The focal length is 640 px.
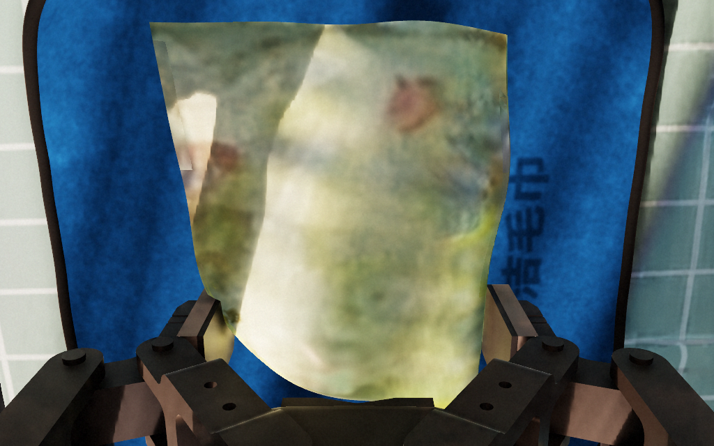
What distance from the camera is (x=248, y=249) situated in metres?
0.17

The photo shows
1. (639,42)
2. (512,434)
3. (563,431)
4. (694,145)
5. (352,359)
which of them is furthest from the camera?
(694,145)

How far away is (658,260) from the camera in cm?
33.8

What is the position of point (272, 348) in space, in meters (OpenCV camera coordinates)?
(-0.023, 0.035, 0.177)

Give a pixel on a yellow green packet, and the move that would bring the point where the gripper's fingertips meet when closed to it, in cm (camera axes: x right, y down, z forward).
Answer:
[322, 212], offset (-0.9, -2.9, -3.7)

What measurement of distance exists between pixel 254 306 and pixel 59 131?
19.3 cm

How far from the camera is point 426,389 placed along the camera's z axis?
18.7cm

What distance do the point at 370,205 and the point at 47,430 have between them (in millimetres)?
85

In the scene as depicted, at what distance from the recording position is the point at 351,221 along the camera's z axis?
16.0cm

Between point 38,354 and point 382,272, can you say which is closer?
point 382,272

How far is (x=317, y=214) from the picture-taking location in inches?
6.31

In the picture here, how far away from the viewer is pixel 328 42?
0.15 m

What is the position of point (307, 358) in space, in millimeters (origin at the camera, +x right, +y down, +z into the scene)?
(-14, 37, 175)

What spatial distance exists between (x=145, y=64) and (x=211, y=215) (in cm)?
16.1

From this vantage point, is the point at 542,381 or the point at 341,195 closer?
the point at 542,381

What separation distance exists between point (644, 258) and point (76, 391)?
0.29 m

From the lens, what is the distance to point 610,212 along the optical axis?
0.32 m

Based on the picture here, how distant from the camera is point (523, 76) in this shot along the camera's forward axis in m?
0.30
